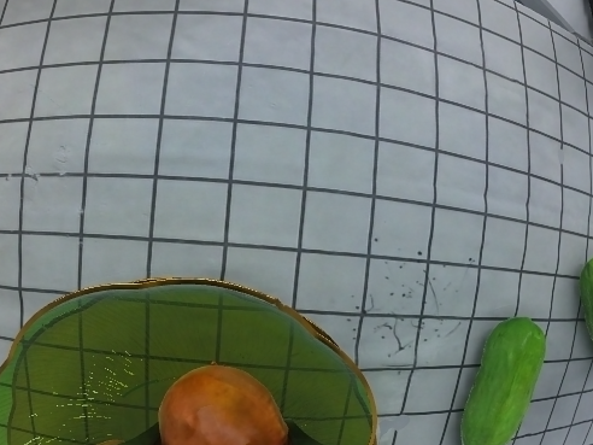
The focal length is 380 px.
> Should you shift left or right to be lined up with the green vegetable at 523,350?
right
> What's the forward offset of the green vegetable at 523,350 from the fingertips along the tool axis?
1.9 cm
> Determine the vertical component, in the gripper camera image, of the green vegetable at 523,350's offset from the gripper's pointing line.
up by 3.5 cm
